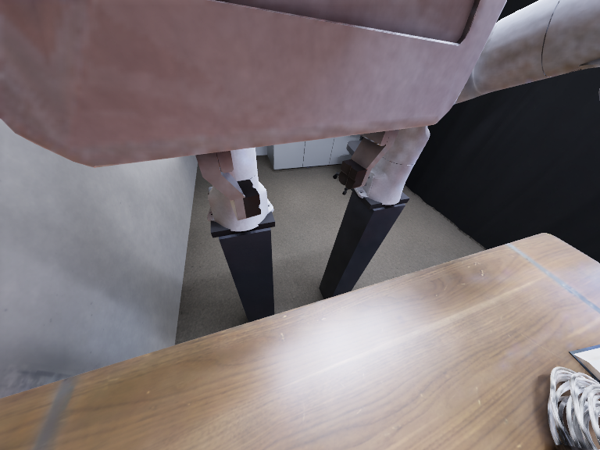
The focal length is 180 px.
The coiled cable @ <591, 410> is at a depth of 0.259 m.
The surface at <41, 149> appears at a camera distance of 0.506 m.
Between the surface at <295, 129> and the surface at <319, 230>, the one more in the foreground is the surface at <295, 129>.
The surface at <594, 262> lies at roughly 0.536 m from the camera.
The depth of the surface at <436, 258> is 1.614 m.
